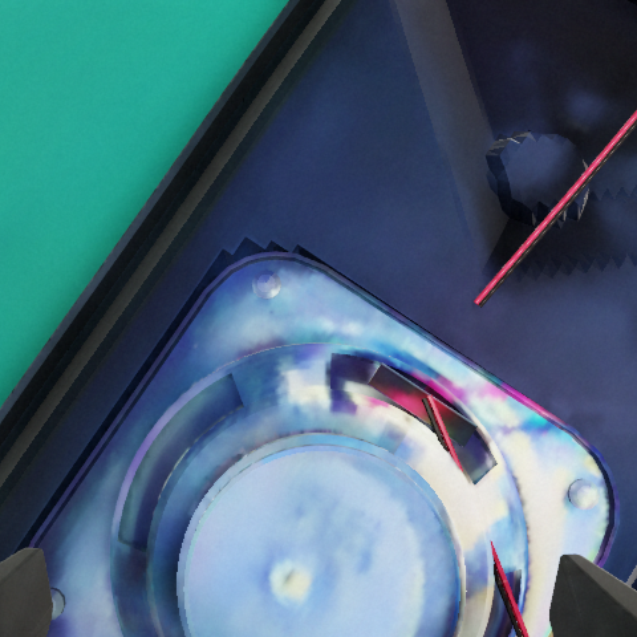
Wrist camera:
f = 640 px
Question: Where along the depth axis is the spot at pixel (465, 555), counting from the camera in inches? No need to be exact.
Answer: Roughly 5 inches from the viewpoint.

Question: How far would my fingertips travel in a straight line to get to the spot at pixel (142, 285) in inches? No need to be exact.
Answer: It measures 3 inches.

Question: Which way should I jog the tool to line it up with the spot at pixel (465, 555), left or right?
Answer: The answer is right.

